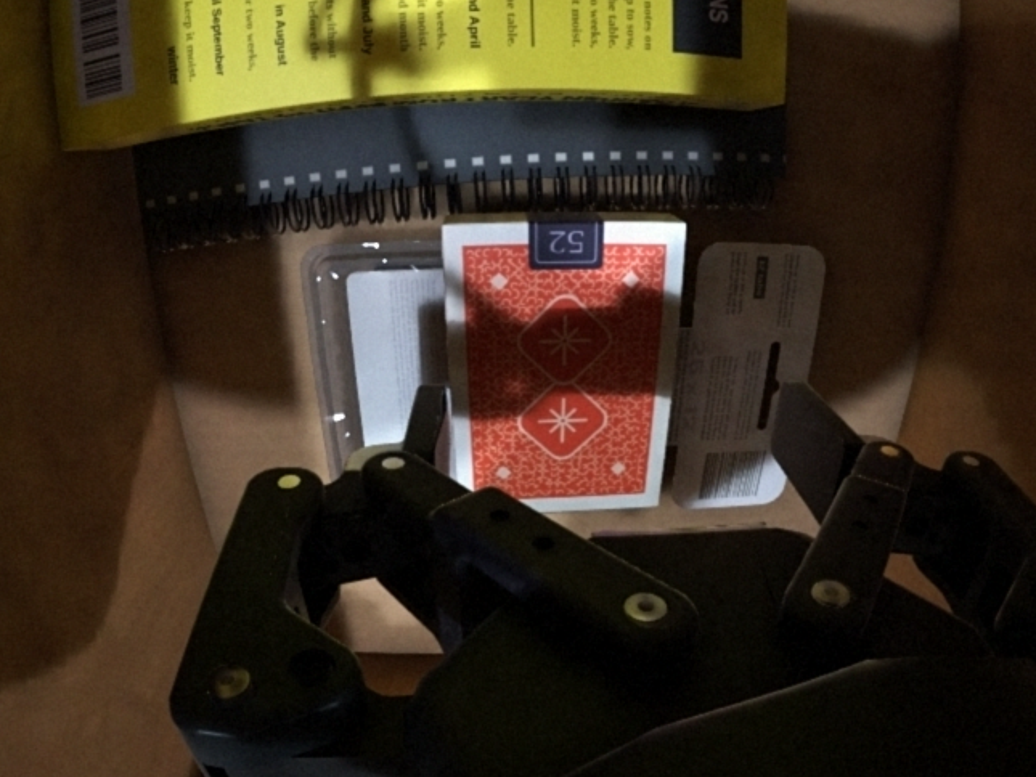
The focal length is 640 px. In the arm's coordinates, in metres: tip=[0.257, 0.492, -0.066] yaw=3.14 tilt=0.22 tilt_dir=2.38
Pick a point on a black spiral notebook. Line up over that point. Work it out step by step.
Black spiral notebook: at (677, 138)
Where the gripper would land: (598, 377)
Offset right in the picture ≈ 0.033 m
Offset up in the picture ≈ 0.062 m
Picture right, in the arm's axes = (cos(yaw), sin(yaw)) = (cos(3.14), sin(3.14)) = (-1.000, 0.002)
Picture up, in the arm's axes = (-sin(yaw), cos(yaw)) = (-0.002, -1.000)
Move = offset right * picture right + offset up * picture up = 0.033 * (-1.000, 0.002) + 0.062 * (-0.002, -1.000) = (-0.033, -0.062) m
Goal = tip + move = (0.257, 0.492) + (-0.033, -0.062) = (0.224, 0.430) m
Distance to move = sqrt((-0.033)^2 + (-0.062)^2) = 0.070 m
Lined up already (within 0.02 m)? 0.070 >= 0.02, so no
